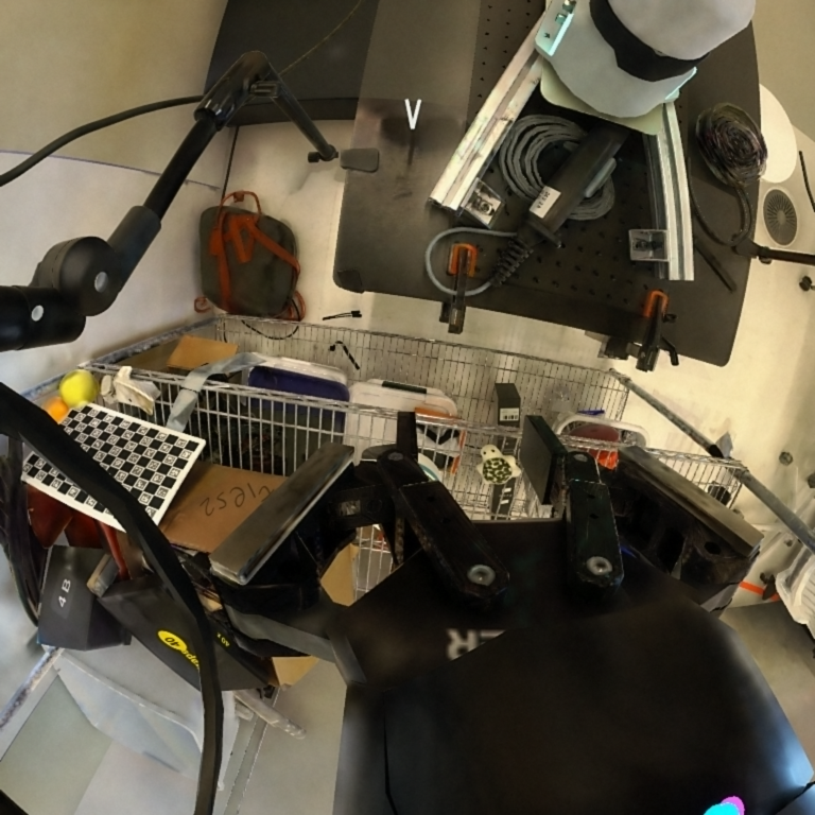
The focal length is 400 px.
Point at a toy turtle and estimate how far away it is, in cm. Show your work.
Location: (491, 463)
Opposite edges: (486, 444), (505, 482)
Size in the image = √((505 − 486)² + (482 − 444)²) = 42 px
Actual size ≈ 6.6 cm
Depth = focal length × actual size ÷ size in the image = 400 × 6.6 ÷ 42 = 62.9 cm
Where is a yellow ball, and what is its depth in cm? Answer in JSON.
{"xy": [73, 389], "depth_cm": 52.9}
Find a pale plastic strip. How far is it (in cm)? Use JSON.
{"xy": [175, 420], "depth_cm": 61.2}
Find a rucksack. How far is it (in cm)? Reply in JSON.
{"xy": [253, 287], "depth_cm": 112.5}
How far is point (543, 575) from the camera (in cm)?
7.8
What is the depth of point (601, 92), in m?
0.295
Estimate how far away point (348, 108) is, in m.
0.910
